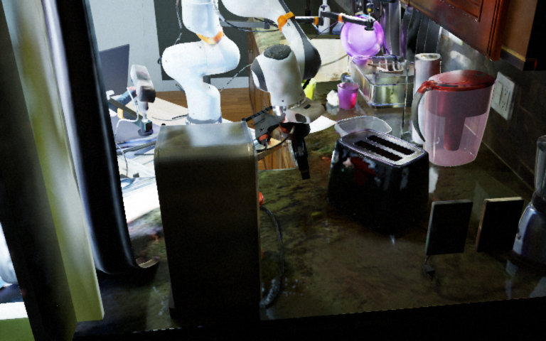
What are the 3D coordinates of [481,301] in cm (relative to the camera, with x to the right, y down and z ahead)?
(43.8, 27.5, 116.1)

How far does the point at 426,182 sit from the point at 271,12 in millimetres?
593

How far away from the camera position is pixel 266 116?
4.674 feet

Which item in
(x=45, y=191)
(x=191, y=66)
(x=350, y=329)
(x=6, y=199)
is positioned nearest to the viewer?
(x=6, y=199)

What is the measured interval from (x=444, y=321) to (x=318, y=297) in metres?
0.271

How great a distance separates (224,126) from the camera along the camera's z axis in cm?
110.2

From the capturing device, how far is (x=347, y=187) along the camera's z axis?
55.88 inches

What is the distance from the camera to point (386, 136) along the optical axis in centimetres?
145.4

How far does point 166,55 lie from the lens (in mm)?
1725

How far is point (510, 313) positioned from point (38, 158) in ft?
3.242

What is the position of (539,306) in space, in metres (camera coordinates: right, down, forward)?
(0.581, 0.296, 1.202)

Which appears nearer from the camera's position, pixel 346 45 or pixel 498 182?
pixel 498 182

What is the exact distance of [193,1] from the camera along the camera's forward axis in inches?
64.65

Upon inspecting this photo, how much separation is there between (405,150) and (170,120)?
3.877 ft

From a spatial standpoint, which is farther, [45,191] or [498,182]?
[498,182]

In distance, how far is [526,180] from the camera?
5.231 feet

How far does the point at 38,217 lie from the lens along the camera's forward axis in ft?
2.852
